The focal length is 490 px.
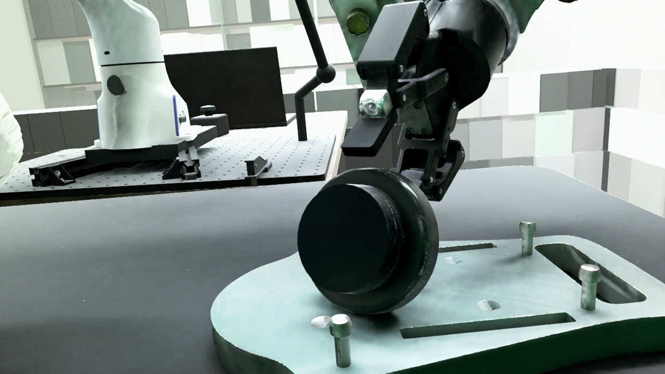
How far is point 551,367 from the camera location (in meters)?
0.261

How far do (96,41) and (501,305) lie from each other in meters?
0.797

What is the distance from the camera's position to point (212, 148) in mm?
1080

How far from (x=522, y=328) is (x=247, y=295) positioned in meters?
0.171

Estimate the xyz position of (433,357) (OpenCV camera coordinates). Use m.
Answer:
(0.050, 0.085, 0.244)

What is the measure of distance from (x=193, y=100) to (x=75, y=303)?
1.164m

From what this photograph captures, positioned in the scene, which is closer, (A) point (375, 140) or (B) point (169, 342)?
(A) point (375, 140)

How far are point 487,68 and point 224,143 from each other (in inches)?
34.53

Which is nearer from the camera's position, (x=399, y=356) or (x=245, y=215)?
(x=399, y=356)

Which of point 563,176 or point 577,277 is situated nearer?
point 577,277

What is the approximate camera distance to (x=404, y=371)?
0.237 metres

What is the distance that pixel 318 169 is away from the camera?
30.98 inches

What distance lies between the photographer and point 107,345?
0.322 metres

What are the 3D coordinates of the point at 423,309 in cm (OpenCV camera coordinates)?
(5.4, 7.3, 29.2)

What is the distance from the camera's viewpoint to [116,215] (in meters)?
0.629

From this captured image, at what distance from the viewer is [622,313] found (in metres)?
0.271

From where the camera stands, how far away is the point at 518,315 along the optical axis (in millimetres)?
277

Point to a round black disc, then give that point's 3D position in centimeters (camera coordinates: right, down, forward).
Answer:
(371, 267), at (2.1, 4.3, 26.3)
